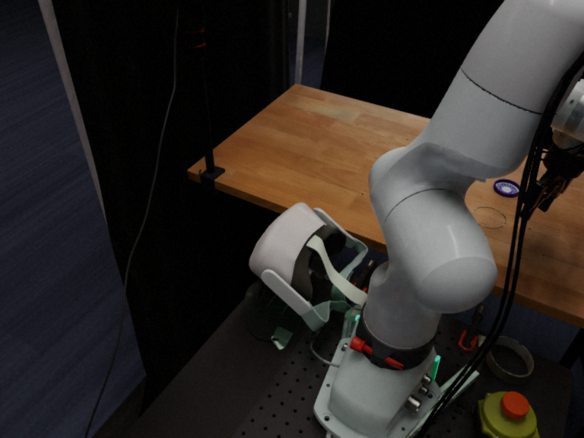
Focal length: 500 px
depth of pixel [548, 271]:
42 inches
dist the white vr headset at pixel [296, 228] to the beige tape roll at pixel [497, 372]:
17 inches
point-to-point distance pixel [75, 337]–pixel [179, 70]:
48 inches
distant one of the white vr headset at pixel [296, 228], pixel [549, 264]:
pixel [549, 264]
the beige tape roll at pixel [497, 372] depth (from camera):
35 inches
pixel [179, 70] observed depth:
49 inches
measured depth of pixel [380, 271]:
28 inches
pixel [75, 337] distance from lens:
77 inches
